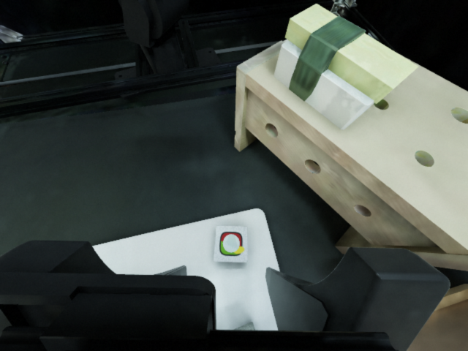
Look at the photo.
Give the straight-line distance between the spot at (259, 66) and the tool tip.
Approximately 181 millimetres
Estimate the straight-line distance from the gripper tips to the spot at (85, 127).
Approximately 312 millimetres
How far away from the viewer does the spot at (67, 183) sit?
Approximately 229 millimetres
up or down in the cam view to aim at the spot at (67, 183)
Up
What's the lateral misalignment of the spot at (67, 183) relative to the jaws?
230 millimetres left
